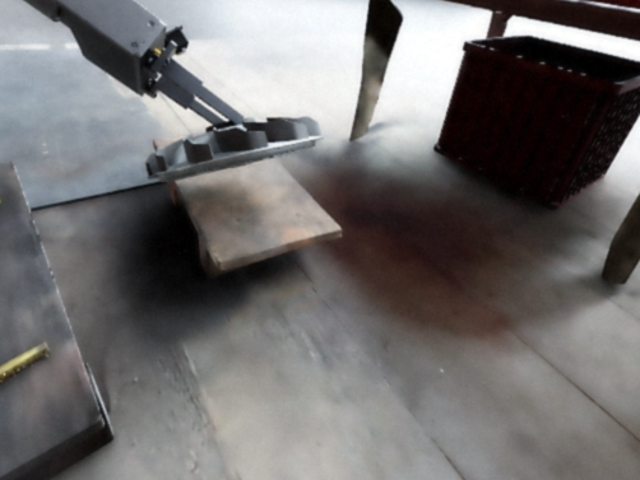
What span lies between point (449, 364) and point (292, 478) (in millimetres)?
214

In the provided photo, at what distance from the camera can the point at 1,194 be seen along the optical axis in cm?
49.2

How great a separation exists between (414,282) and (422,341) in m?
0.101

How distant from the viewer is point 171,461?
0.373 meters

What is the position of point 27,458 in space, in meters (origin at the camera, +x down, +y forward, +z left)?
(0.145, 0.282, 0.197)

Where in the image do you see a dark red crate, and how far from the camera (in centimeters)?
(564, 125), 68.8 centimeters

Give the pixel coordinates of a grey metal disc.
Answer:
(236, 148)

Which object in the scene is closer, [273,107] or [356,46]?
[273,107]

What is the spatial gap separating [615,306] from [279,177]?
1.719 ft

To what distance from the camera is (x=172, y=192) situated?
0.644 m

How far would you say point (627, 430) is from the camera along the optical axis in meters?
0.439

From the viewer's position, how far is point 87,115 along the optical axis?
0.871m

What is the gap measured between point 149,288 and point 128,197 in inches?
8.77

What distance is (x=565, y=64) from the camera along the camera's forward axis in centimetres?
86.7

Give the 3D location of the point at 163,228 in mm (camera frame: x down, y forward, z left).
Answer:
(-23, 609, 243)

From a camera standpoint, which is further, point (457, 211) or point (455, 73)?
point (455, 73)

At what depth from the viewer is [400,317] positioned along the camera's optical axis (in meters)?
0.523

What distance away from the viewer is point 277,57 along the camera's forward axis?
1423 millimetres

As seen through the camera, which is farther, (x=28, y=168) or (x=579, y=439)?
(x=28, y=168)
